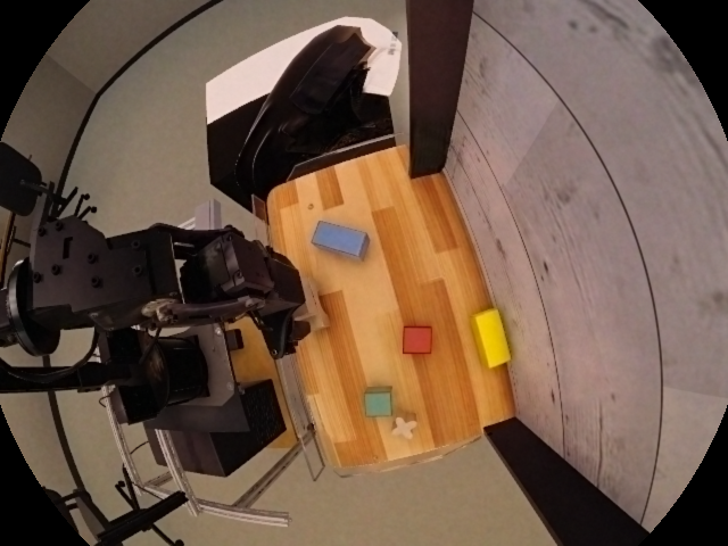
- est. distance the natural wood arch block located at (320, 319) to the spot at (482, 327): 17.6 cm.
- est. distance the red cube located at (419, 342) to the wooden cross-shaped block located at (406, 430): 9.9 cm.
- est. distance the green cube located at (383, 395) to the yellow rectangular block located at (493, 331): 13.4 cm.
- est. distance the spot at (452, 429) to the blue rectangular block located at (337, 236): 26.7 cm.
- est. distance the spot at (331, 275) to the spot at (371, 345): 9.6 cm.
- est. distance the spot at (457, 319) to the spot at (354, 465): 22.6 cm.
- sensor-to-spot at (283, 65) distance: 48.6 cm.
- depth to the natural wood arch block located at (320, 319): 28.7 cm.
